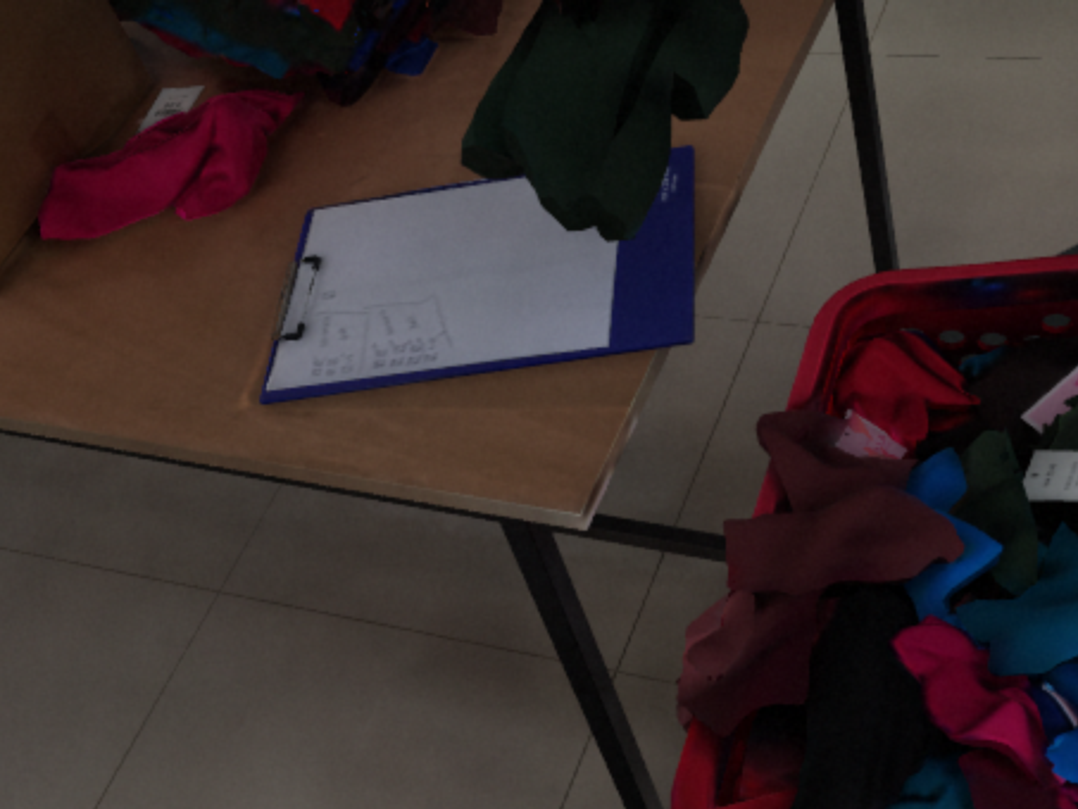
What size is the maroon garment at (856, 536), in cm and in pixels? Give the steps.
Physical span ~ 13.8 cm
Edges: (725, 552), (953, 526)
Span in pixels = sqrt((953 - 725)**2 + (552 - 526)**2) = 229 px
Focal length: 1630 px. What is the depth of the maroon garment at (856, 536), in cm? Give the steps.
Depth = focal length * physical span / span in pixels = 1630 * 13.8 / 229 = 98.2 cm
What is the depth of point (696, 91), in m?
1.14
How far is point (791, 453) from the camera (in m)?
1.00
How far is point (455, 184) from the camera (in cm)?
141.2
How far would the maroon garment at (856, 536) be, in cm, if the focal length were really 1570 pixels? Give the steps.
Depth = focal length * physical span / span in pixels = 1570 * 13.8 / 229 = 94.6 cm
